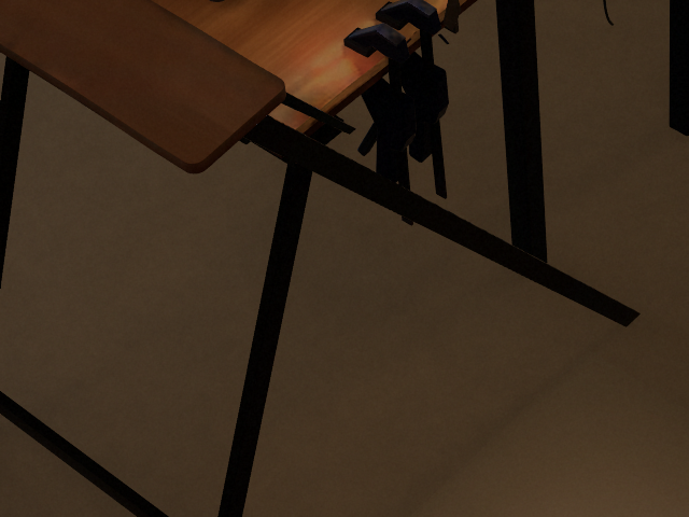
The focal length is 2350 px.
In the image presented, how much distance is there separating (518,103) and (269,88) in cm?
76.1

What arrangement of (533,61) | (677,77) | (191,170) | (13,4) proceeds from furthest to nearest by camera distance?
(677,77) > (533,61) > (13,4) > (191,170)

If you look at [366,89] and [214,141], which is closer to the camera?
[214,141]

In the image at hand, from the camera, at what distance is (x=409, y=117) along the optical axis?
8.258 ft

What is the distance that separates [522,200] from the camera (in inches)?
124.21

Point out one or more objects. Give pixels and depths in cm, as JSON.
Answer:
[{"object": "dark blue clamp", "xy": [390, 97], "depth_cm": 250.9}]

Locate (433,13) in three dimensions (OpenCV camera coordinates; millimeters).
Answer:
(93, -256, 2459)

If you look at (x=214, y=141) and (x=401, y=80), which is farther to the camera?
(x=401, y=80)

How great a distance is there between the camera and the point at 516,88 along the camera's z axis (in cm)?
300.4

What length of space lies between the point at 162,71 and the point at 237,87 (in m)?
0.08

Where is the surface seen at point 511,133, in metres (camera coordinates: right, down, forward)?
(0.219, -0.164, 3.073)

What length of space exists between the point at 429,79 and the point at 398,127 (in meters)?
0.06

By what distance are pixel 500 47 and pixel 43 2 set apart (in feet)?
2.41

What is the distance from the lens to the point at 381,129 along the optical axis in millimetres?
2551

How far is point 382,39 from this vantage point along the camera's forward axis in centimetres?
244.5

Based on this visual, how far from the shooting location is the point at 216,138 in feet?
7.48

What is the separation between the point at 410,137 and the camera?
8.331ft

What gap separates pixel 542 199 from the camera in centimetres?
317.5
